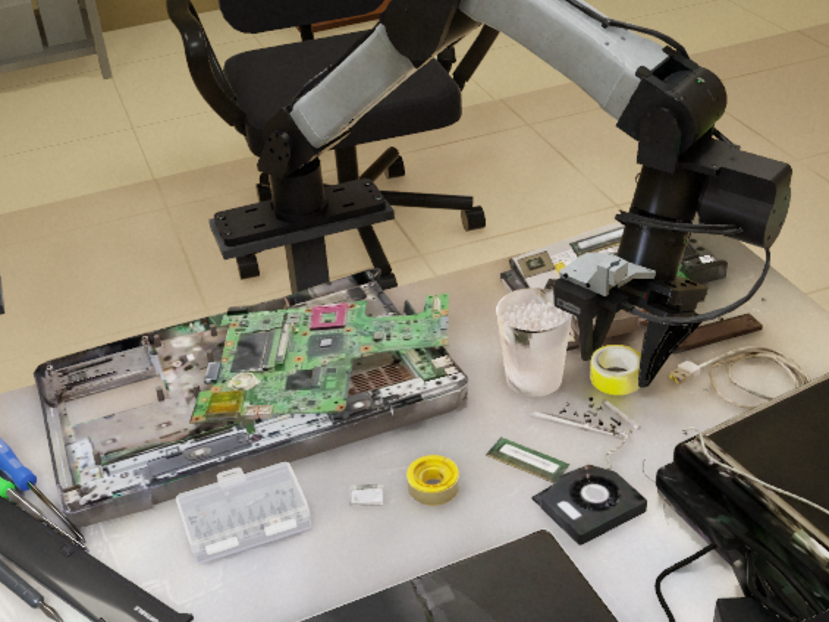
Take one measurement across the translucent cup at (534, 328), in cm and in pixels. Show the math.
Real size: about 10.1 cm
Opposite edges: (534, 287), (534, 396)
Apparent size = 396 - 287 = 109 px
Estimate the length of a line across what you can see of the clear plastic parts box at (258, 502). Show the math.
Real size: about 9.9 cm
Opposite edges: (184, 526), (300, 489)
Apparent size = sqrt((300 - 184)^2 + (526 - 489)^2) = 122 px
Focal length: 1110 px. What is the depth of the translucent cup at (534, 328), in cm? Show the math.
Depth = focal length * real size / apparent size = 1110 * 10.1 / 109 = 102.9 cm
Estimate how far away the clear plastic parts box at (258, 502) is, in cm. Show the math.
Depth = focal length * real size / apparent size = 1110 * 9.9 / 122 = 90.1 cm
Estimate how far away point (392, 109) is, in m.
2.314
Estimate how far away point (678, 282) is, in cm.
99.8
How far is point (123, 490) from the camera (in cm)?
93.8
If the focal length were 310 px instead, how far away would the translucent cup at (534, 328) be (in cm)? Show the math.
Depth = focal length * real size / apparent size = 310 * 10.1 / 109 = 28.7 cm
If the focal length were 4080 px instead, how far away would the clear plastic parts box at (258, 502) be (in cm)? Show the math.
Depth = focal length * real size / apparent size = 4080 * 9.9 / 122 = 331.1 cm
